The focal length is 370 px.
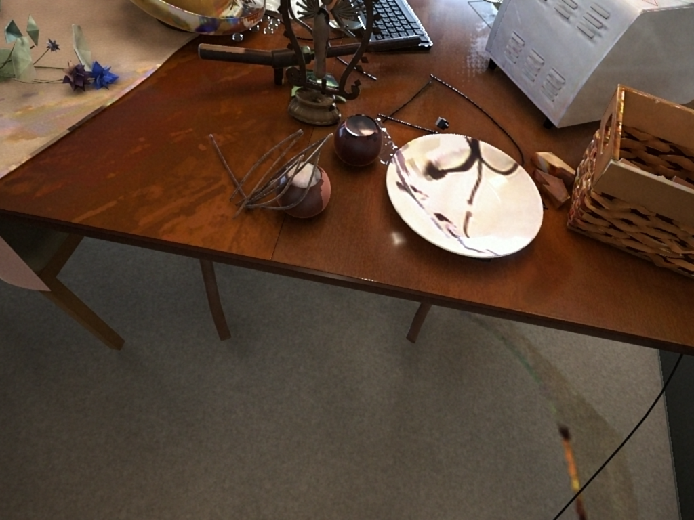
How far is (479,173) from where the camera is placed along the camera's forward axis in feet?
1.864

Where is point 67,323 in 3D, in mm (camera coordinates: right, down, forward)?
(-854, 196, 1140)

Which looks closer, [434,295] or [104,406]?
[434,295]

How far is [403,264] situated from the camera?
1.559ft

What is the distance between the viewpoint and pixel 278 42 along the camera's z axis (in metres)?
0.710

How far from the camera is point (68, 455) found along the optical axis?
0.963 metres

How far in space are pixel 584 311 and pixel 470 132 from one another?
1.111 ft

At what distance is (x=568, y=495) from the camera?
1.049m

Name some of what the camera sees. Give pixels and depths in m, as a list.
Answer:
- wooden block [556, 167]: 0.583 m
- dark burgundy round container [362, 144]: 0.513 m
- white plate [461, 188]: 0.551 m
- dark rod [229, 53]: 0.567 m
- artificial flowers [19, 64]: 0.509 m
- sticks [297, 162]: 0.430 m

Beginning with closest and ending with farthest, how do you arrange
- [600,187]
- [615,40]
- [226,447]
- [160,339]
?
[600,187] < [615,40] < [226,447] < [160,339]

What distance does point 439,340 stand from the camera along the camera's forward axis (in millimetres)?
1253

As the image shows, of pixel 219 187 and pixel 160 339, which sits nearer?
pixel 219 187

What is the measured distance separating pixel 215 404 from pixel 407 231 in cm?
85.6

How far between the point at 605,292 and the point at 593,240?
0.085 meters

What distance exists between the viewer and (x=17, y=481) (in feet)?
3.029

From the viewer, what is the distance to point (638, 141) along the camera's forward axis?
0.556 m

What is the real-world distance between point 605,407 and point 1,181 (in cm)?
156.7

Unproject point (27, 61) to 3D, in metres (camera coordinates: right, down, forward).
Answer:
(-0.443, -0.276, 0.517)
